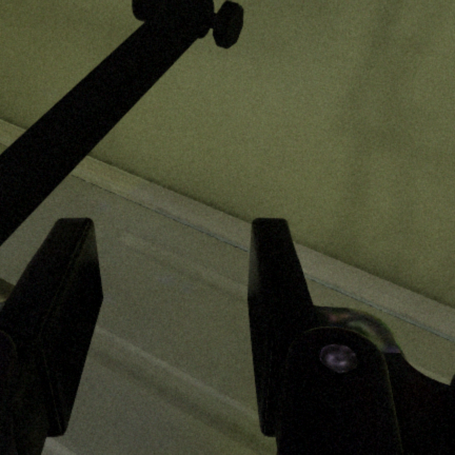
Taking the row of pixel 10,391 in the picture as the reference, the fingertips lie above it.
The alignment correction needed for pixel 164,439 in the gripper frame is 1.1 inches to the left and 12.4 inches down.
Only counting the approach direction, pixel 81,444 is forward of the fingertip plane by 7.5 inches.
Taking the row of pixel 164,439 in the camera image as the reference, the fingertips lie above it.
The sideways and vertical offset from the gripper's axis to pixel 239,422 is 1.6 inches to the right and 13.3 inches down.
